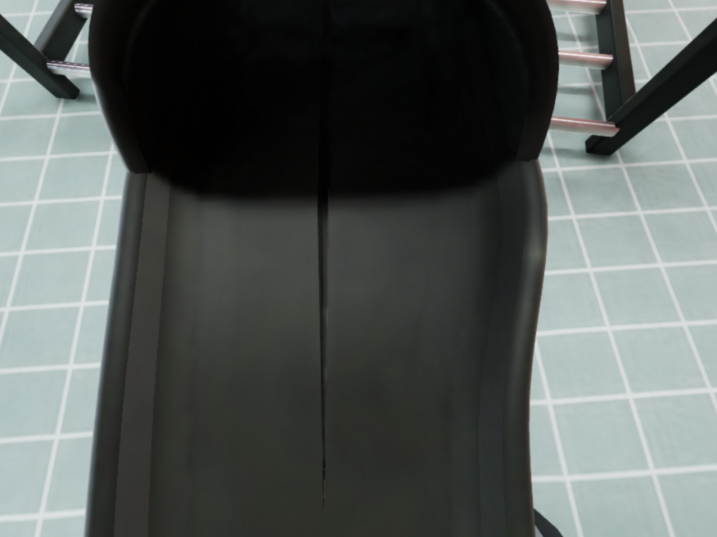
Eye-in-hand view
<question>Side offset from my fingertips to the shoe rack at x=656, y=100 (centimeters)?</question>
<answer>18.2 centimetres to the right</answer>
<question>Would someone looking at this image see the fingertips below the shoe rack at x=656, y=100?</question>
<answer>yes</answer>
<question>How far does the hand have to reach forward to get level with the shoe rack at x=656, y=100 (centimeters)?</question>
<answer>~10.4 centimetres</answer>
